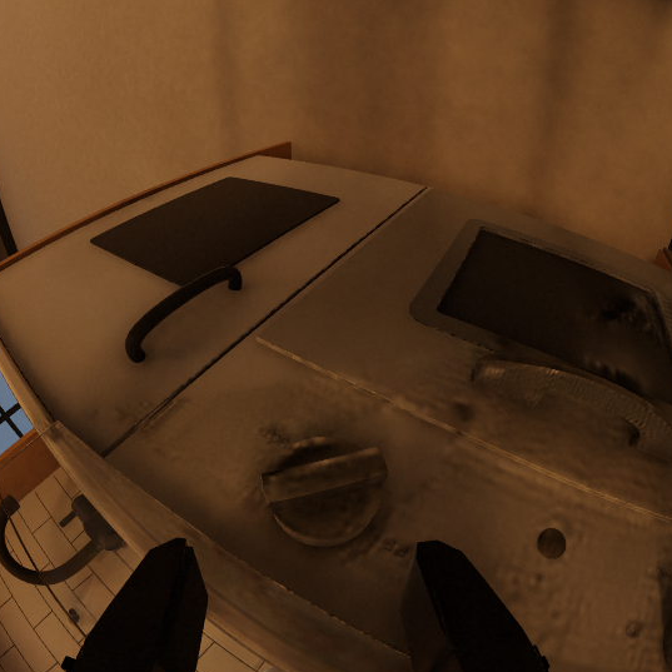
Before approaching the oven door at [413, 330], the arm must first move 0.06 m right and 0.03 m up.
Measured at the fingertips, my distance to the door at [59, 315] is 0.23 m.
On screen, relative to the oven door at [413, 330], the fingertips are lower.
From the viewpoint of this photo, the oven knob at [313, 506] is 0.11 m away.
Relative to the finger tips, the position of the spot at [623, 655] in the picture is lower.
